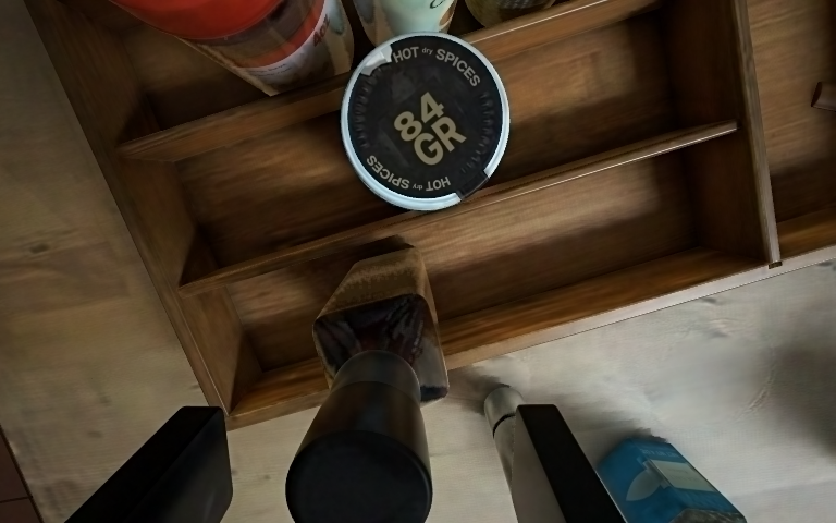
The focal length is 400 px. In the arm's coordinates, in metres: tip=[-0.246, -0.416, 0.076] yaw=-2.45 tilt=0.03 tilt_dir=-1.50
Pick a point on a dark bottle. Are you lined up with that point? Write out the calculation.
Dark bottle: pixel (395, 340)
Spot straight below the gripper: (388, 338)
Gap right in the image ≈ 0.004 m
Gap up in the image ≈ 0.006 m
Image right, in the arm's axes = (cos(yaw), sin(yaw)) = (cos(-2.45), sin(-2.45)) = (-0.770, -0.638)
Image up, in the arm's axes = (-sin(yaw), cos(yaw)) = (0.638, -0.770)
Move = gap right × image right + gap up × image up = 0.004 × (-0.770, -0.638) + 0.006 × (0.638, -0.770) = (0.001, -0.007) m
New position = tip + move = (-0.246, -0.416) + (0.001, -0.007) = (-0.245, -0.423) m
Length of the move = √(0.001² + (-0.007)²) = 0.007 m
Lined up (within 0.02 m)? 0.007 < 0.02, so yes
